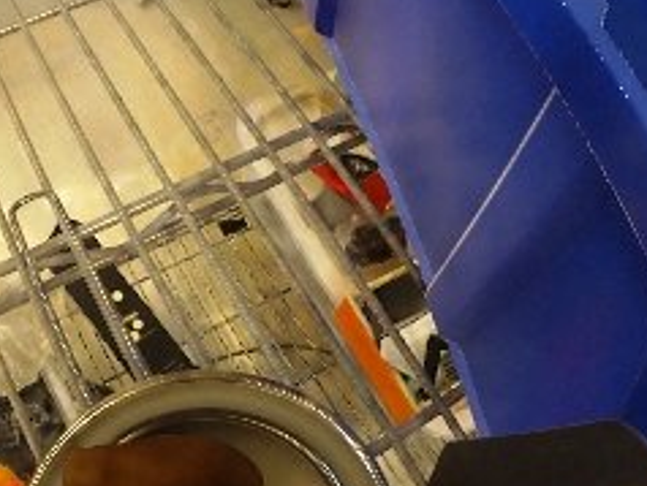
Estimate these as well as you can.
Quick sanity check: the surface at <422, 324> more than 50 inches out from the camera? No.
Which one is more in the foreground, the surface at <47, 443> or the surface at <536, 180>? The surface at <536, 180>.
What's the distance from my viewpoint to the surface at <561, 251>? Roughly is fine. 5 inches.
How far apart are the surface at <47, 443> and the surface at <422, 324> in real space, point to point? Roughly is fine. 17 inches.
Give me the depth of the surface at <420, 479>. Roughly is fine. 8 inches.
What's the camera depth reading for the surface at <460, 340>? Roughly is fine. 8 inches.
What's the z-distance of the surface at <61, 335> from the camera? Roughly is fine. 6 inches.
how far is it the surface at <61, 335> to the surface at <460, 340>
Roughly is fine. 5 inches.
